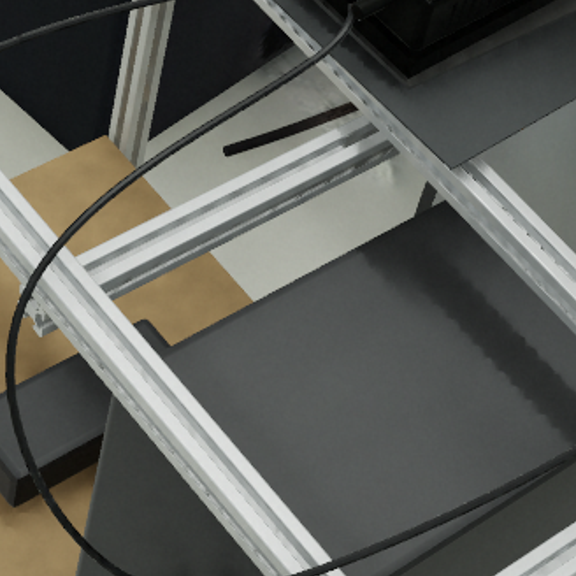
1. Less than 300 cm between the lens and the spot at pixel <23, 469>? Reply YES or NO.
YES.
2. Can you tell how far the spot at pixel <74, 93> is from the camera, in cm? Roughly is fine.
173
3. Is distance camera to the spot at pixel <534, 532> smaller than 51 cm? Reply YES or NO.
NO.
